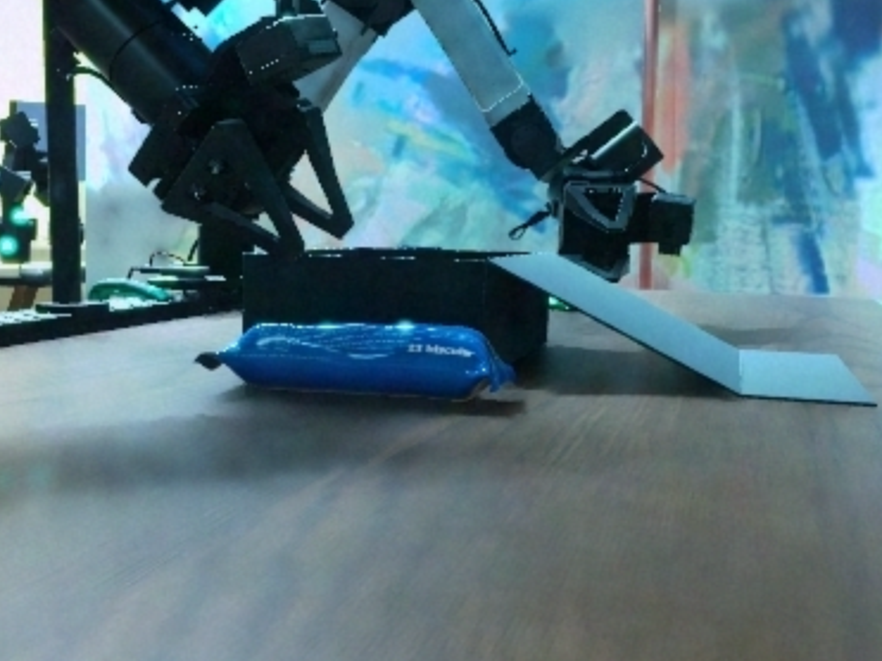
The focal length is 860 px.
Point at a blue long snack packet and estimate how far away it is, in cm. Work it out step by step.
Position in the image: (448, 374)
Edge pixels: (226, 349), (510, 367)
Apparent size = sqrt((510 - 226)^2 + (367 - 349)^2) = 285 px
Real size: about 16.3 cm
Depth = focal length * real size / apparent size = 860 * 16.3 / 285 = 49.2 cm
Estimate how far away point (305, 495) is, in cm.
32.2
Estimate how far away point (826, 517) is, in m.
0.310
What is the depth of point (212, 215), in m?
0.484
